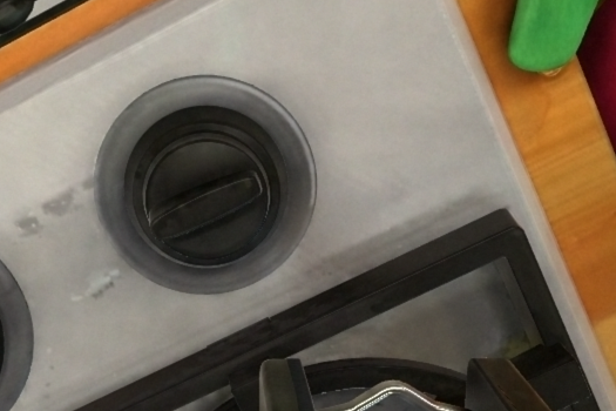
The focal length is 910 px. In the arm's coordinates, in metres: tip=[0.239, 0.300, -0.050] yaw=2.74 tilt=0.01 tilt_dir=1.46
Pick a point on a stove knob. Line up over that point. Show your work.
Stove knob: pixel (195, 167)
Spot straight below the gripper: (351, 326)
Offset right in the image ≈ -0.035 m
Offset up in the image ≈ 0.038 m
Image right, in the arm's axes = (cos(yaw), sin(yaw)) = (cos(2.74), sin(2.74)) = (-0.920, 0.391)
Image up, in the arm's axes = (-sin(yaw), cos(yaw)) = (-0.391, -0.920)
Move = offset right × image right + offset up × image up = -0.035 × (-0.920, 0.391) + 0.038 × (-0.391, -0.920) = (0.017, -0.049) m
New position = tip + move = (0.239, 0.300) + (0.017, -0.049) = (0.256, 0.251) m
Length of the move = √(0.017² + (-0.049)²) = 0.052 m
Lined up before moving (within 0.02 m)? 0.052 ≥ 0.02, so no
